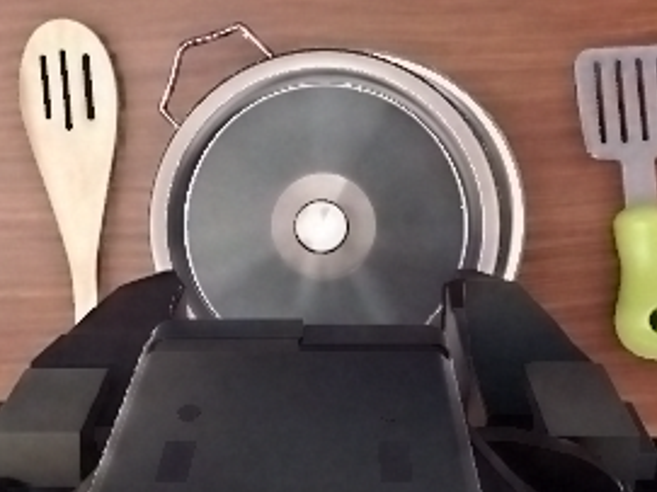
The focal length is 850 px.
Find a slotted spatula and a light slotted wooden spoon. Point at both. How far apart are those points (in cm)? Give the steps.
Slotted spatula: at (641, 262), depth ~ 26.4 cm
Light slotted wooden spoon: at (86, 190), depth ~ 27.4 cm
Offset across the image ~ 17.7 cm
Depth offset = 27.4 - 26.4 = 1.0 cm
Total distance = sqrt(offset across the image**2 + depth offset**2) = sqrt(17.7**2 + 1.0**2) = 17.7 cm
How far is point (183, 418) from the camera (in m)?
0.07
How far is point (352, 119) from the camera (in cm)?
23.8
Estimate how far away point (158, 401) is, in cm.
6.9
